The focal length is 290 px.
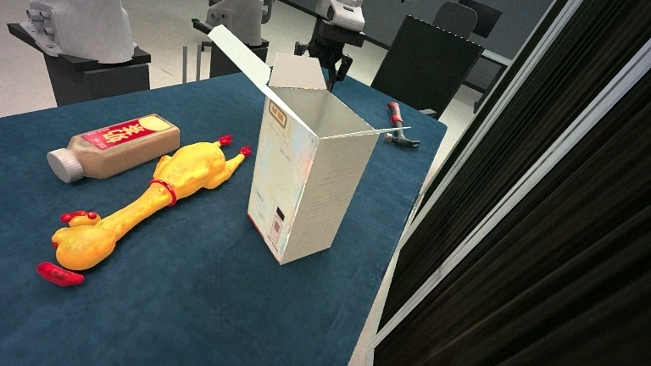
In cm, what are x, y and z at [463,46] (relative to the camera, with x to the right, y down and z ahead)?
(79.5, -79.0, 166.5)

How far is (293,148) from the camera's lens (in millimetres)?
300

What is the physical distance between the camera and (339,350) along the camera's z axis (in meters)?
0.326

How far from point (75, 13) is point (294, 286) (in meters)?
0.666

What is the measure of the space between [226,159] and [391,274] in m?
1.065

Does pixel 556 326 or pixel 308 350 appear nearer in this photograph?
pixel 308 350

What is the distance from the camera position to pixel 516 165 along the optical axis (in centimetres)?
69.4

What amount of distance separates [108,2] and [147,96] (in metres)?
0.193

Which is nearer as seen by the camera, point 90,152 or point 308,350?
point 308,350

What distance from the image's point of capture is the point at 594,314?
0.359m

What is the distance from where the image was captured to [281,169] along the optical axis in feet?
1.077

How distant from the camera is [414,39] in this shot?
5.749 feet

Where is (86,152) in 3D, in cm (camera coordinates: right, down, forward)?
(-31.1, -4.0, 37.5)

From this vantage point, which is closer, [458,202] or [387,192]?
[387,192]

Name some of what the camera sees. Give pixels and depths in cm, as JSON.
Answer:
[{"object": "yellow rubber chicken", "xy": [186, 175], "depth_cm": 39.3}, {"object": "brown drink bottle", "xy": [130, 144], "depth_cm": 41.2}, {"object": "white open cardboard box", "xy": [312, 139], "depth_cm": 27.2}]

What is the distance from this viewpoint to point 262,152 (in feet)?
1.171

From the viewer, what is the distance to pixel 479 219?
0.740m

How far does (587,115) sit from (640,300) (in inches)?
12.95
